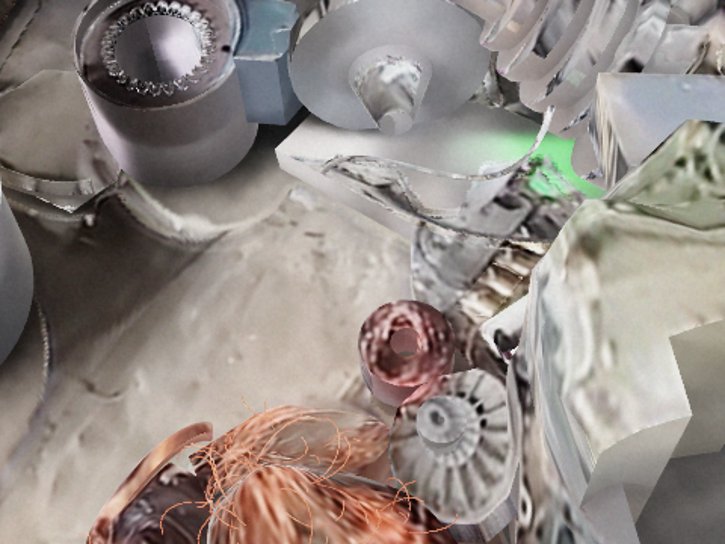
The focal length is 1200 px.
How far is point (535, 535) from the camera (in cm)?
59.3
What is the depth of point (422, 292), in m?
0.710
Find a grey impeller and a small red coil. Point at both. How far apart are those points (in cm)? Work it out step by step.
Grey impeller: at (440, 454), depth ≈ 62.9 cm
Small red coil: at (407, 324), depth ≈ 67.5 cm
Offset across the image ≈ 6.7 cm
Depth offset = 67.5 - 62.9 = 4.6 cm
Total distance = sqrt(offset across the image^2 + depth offset^2) = sqrt(6.7^2 + 4.6^2) = 8.1 cm
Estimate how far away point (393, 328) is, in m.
0.674
